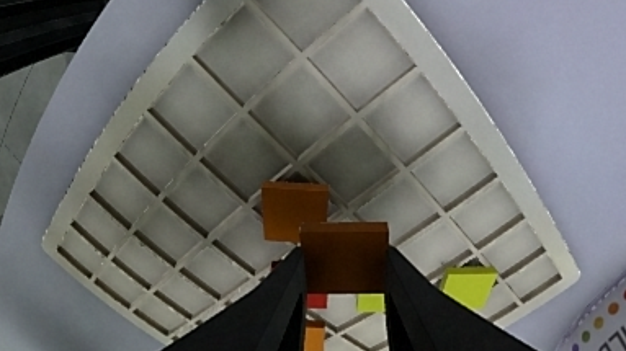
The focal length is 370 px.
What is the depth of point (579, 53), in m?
0.127
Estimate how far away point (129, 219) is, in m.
0.152
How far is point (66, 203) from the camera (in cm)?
14.0
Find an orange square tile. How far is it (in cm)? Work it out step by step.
Location: (335, 263)
Edge pixels: (304, 257), (385, 257)
Apparent size = 385 − 304 = 81 px
Actual size ≈ 2.4 cm
Depth = focal length × actual size ÷ apparent size = 370 × 2.4 ÷ 81 = 11.0 cm
